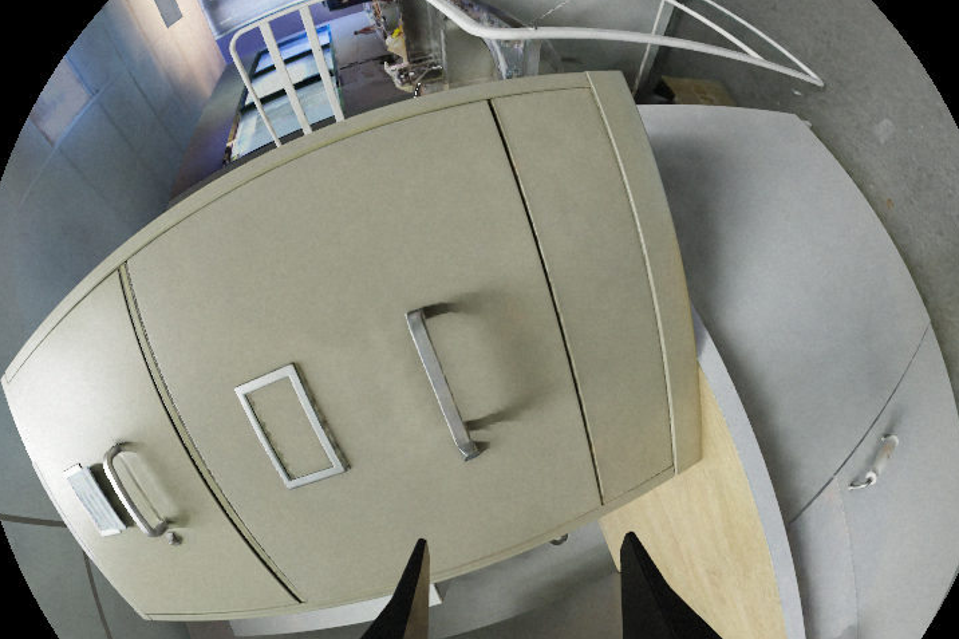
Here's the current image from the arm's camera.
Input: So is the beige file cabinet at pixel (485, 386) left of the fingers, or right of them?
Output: Looks like left.
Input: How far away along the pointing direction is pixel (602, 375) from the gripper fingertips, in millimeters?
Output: About 163 mm.
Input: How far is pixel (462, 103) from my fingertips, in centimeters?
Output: 26.0 cm in a straight line.
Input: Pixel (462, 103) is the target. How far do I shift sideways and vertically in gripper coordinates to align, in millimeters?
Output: Move the gripper 33 mm left and 197 mm up.
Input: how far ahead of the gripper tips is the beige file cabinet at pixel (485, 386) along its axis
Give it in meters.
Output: That'd be 0.142 m.
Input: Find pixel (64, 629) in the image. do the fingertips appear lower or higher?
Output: The fingertips are higher in the image.
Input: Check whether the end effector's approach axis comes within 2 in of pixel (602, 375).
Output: no
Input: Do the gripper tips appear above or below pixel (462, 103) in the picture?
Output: The gripper tips appear below pixel (462, 103) in the picture.
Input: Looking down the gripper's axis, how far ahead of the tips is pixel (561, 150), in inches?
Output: Something like 7.0 in.
